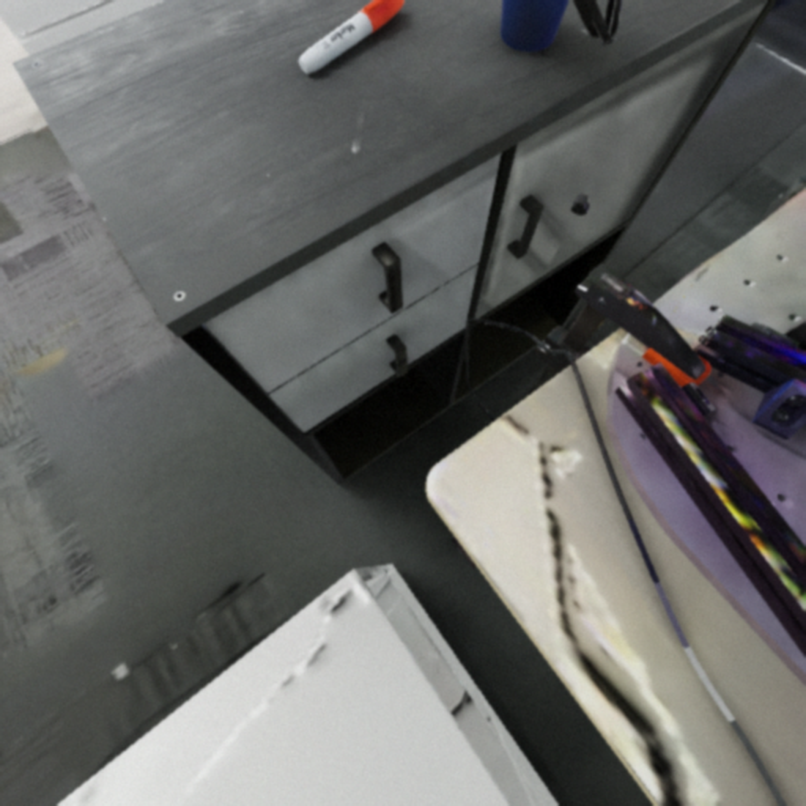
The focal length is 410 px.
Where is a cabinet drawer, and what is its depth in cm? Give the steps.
Position in the image: (433, 244)
Endpoints: (234, 358), (489, 211)
Size in the image = √((489 - 234)² + (358 - 211)²) = 294 px
True size ≈ 31.9 cm
Distance = focal length × true size / size in the image = 410 × 31.9 / 294 = 44.5 cm
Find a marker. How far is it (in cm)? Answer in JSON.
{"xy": [343, 35], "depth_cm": 40.7}
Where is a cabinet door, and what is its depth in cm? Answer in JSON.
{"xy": [614, 144], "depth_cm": 51.6}
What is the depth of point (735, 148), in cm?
138.9
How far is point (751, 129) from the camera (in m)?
1.418
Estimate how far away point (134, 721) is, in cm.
86.2
